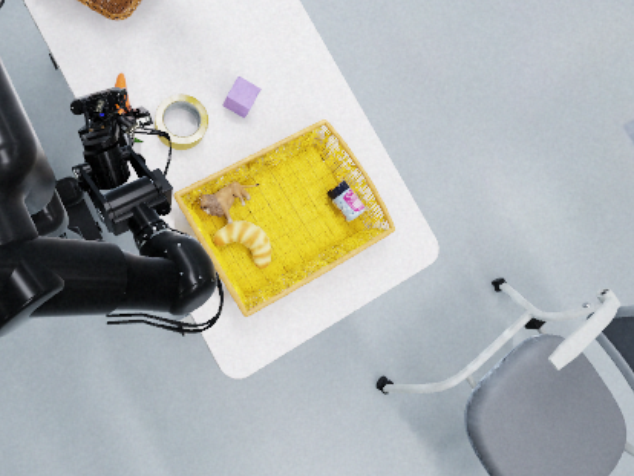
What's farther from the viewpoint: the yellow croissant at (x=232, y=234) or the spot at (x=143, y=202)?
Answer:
yellow croissant at (x=232, y=234)
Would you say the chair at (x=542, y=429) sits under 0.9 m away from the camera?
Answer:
No
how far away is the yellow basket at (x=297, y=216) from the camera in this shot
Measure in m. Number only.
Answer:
1.19
